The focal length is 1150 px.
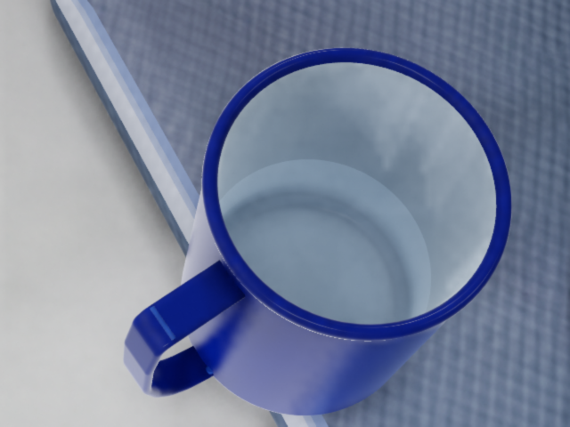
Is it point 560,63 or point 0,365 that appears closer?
point 0,365

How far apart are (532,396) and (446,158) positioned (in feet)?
0.307

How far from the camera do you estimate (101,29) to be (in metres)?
0.374

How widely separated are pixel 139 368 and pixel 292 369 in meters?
0.039

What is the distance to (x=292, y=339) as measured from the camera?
10.53 inches

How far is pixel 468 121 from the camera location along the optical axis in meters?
0.278

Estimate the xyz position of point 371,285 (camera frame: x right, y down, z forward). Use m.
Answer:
(0.026, 0.022, 0.350)

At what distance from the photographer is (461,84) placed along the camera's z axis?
1.274ft

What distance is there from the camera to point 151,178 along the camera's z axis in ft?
1.201

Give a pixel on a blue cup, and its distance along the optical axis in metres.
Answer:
(332,201), 0.354 metres

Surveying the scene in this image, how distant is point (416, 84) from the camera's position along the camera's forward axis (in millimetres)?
282

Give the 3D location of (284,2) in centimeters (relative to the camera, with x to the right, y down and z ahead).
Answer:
(0.0, -7.1, 38.8)

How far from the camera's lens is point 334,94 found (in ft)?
0.968

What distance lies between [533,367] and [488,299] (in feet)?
0.081

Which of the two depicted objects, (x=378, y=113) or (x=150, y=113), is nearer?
(x=378, y=113)

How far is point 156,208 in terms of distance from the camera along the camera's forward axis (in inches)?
14.73

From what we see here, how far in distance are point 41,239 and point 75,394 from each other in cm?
5.1

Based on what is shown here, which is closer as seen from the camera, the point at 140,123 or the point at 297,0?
the point at 140,123
